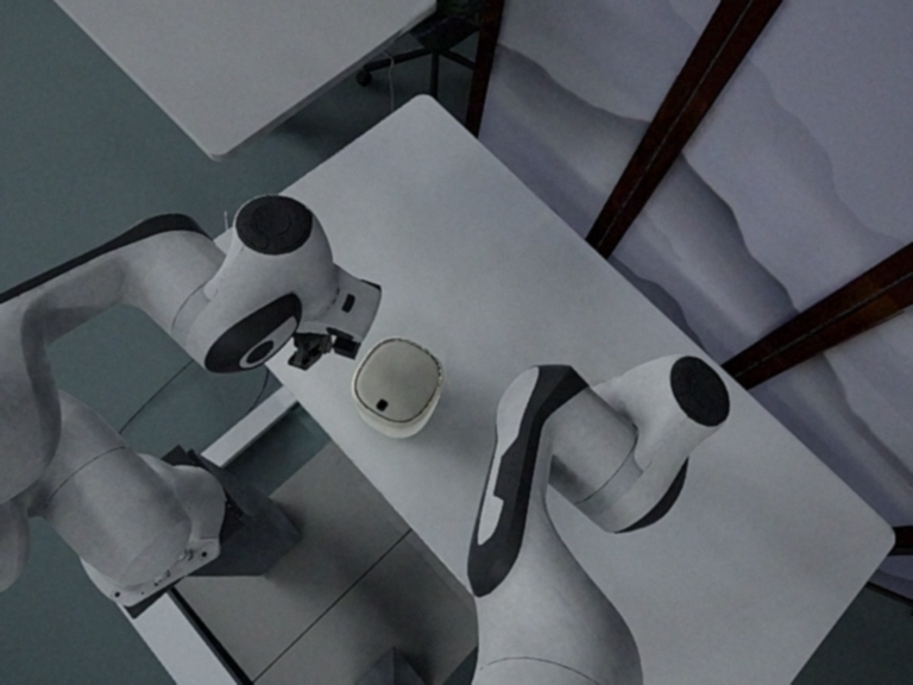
- What's the actual width of the cream trash bin @ (401, 394) in cm? A rough figure will do. Tell me briefly.
- Measured across, the cream trash bin @ (401, 394) comes to 13 cm.
